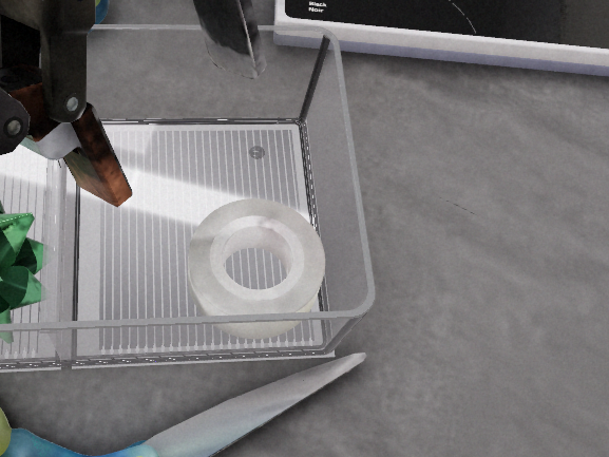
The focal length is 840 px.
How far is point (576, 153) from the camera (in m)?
0.391
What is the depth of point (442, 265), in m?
0.358
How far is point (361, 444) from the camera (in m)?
0.319
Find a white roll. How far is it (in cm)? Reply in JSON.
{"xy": [303, 250], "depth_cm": 32.8}
